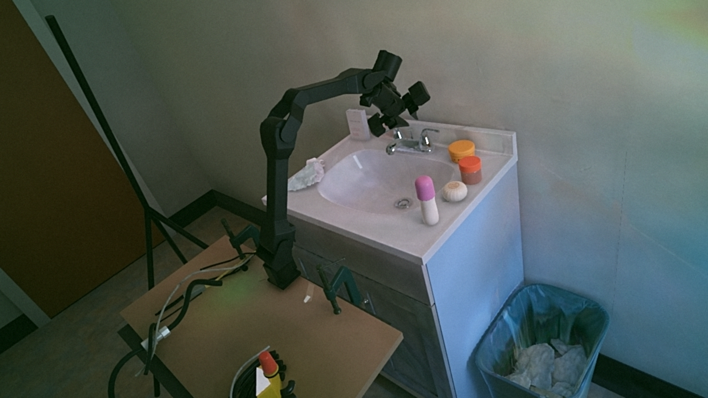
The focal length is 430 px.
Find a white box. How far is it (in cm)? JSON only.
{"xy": [357, 124], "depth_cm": 145.8}
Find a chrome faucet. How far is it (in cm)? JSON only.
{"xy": [402, 144], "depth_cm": 126.9}
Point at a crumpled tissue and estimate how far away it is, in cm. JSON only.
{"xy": [311, 176], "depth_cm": 131.5}
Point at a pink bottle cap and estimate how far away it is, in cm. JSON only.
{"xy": [423, 182], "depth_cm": 94.7}
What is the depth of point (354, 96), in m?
1.490
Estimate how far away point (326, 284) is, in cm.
88.3
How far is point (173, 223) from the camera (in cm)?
176.7
